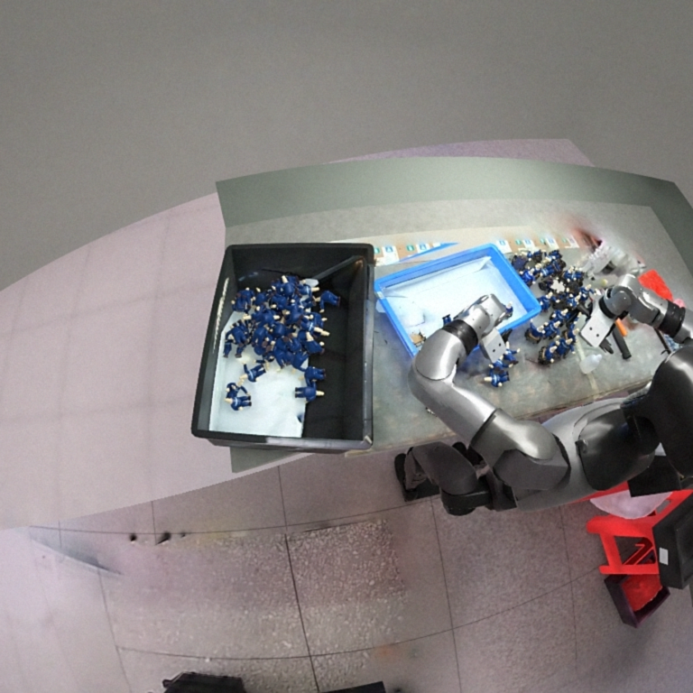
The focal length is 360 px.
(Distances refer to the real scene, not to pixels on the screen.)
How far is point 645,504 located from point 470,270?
1155mm

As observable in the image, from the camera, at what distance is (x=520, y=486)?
0.420 metres

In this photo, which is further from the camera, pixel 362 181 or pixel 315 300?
pixel 362 181

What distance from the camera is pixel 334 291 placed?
2.848 feet

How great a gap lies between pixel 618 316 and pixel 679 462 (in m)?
0.426

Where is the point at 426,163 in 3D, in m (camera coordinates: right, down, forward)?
(0.270, -0.617, 1.084)

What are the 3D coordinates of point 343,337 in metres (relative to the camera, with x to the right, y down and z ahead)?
(-0.007, -0.022, 0.819)

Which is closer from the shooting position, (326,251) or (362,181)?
(326,251)

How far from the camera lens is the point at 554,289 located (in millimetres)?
837

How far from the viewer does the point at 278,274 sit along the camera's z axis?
2.750 feet

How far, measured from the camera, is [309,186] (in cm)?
102.4

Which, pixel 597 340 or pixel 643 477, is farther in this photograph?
pixel 643 477

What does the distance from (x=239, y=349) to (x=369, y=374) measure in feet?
0.966

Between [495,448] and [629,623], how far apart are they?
5.947 feet

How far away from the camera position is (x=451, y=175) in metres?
1.064

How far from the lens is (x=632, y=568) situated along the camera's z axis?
97.8 centimetres

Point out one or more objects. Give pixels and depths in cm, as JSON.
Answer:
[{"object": "blue tray", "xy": [398, 278], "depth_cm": 83.4}]

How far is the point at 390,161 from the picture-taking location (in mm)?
1081
